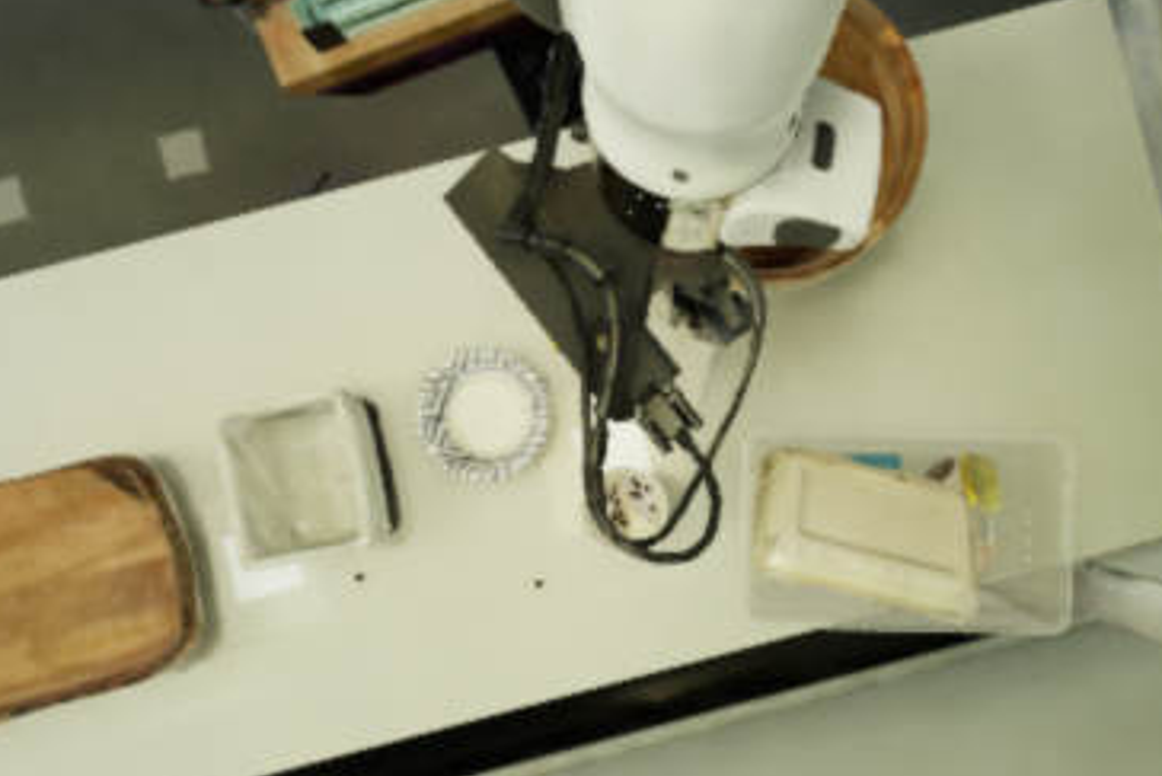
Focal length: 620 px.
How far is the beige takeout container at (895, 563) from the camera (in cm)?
60.7
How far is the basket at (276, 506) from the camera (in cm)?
65.4
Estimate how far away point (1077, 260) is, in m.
0.74
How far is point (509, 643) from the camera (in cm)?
73.9
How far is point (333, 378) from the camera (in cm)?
73.9
